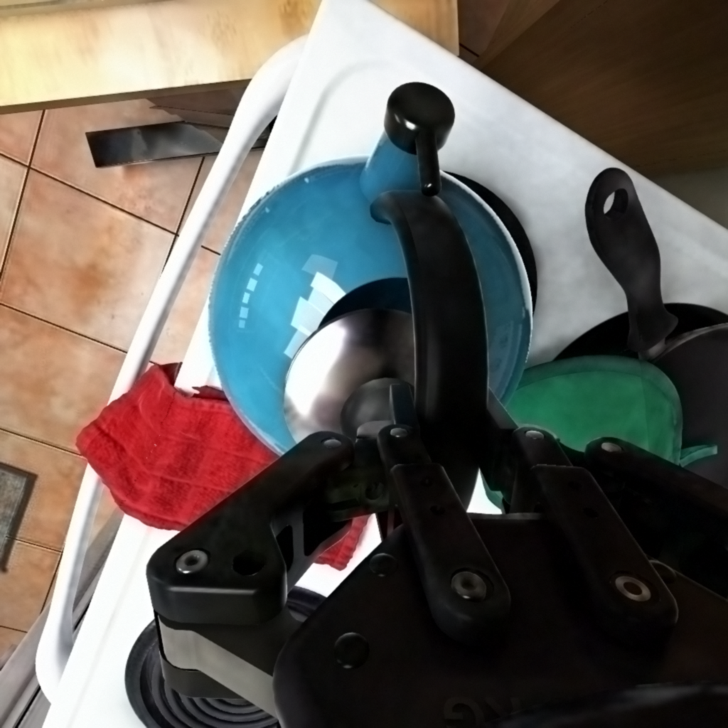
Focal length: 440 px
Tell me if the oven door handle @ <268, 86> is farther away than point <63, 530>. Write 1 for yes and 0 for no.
0
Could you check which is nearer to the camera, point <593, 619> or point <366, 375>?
point <593, 619>
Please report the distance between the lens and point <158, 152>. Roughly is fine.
about 0.97 metres
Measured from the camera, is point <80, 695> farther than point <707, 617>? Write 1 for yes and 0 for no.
1
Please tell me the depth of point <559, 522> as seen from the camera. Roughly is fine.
about 0.08 metres
